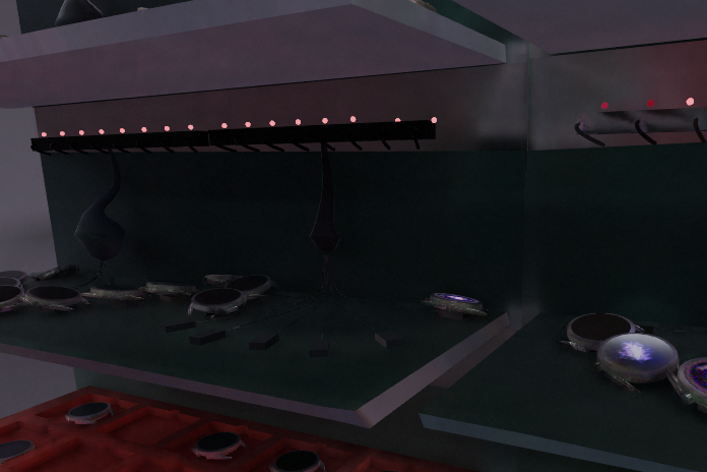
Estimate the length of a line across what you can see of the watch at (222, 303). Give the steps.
Actual size ≈ 4.5 cm
Endpoints: (191, 303), (244, 303)
Size in the image = 244 - 191 = 53 px
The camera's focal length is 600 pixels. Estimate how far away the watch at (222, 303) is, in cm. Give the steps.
Depth = focal length × actual size / size in the image = 600 × 4.5 / 53 = 50.9 cm
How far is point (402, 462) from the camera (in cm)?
58.9
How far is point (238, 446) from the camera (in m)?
0.638
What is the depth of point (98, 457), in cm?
63.4
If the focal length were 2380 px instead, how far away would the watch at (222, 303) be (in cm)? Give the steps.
Depth = focal length × actual size / size in the image = 2380 × 4.5 / 53 = 202.1 cm
